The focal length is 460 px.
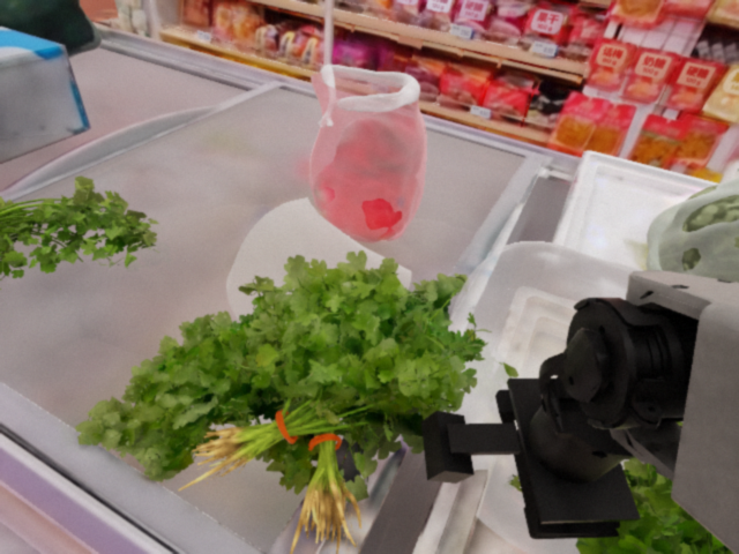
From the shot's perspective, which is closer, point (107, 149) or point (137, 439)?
point (137, 439)

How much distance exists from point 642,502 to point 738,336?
0.727ft

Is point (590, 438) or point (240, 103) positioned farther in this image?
point (240, 103)

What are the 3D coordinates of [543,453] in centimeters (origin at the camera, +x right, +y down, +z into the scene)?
(11.9, 12.0, 31.5)

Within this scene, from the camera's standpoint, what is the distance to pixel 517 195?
2.755ft

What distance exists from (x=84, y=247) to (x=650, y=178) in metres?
0.964

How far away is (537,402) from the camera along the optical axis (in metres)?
0.352

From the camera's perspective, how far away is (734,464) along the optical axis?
0.168 m

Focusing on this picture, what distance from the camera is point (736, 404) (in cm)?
16.7

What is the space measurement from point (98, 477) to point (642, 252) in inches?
30.60

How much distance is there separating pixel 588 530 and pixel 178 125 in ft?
3.132

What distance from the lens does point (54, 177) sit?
754mm

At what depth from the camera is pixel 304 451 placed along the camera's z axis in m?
0.412

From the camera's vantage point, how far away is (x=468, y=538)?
0.368 metres

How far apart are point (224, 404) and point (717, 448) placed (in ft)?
1.172

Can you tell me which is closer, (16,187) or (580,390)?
(580,390)

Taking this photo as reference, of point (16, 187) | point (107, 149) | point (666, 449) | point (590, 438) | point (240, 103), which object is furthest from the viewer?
point (240, 103)

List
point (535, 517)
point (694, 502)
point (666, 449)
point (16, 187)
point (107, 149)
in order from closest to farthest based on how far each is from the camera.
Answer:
point (694, 502) → point (666, 449) → point (535, 517) → point (16, 187) → point (107, 149)

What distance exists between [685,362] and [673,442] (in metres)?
0.047

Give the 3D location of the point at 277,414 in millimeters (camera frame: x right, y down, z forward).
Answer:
(-78, 118, 393)

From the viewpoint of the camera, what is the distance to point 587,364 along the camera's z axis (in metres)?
0.231

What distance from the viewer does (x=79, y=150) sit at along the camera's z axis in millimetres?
786

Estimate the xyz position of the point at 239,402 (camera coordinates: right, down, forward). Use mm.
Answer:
(-111, 107, 392)
